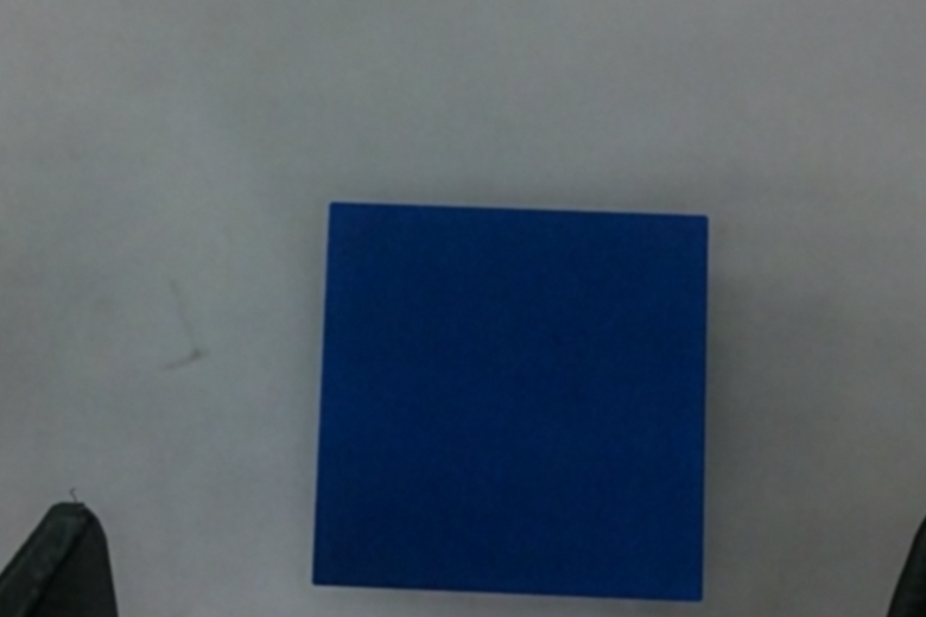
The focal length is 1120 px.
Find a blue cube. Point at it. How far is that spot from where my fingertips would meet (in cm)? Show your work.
Where the fingertips would meet: at (508, 584), depth ≈ 12.7 cm
Blue cube: at (498, 355), depth ≈ 14.5 cm
Ahead = object depth - fingertip depth = 14.5 - 12.7 = 1.8 cm
Right of the fingertips ≈ 0.0 cm
Down from the fingertips ≈ -2.5 cm
Distance = √(ahead² + right² + down²) = √(1.8² + 0.0² + (-2.5)²) = 3.1 cm
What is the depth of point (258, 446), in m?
0.20
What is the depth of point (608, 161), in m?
0.20
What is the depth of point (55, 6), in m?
0.20
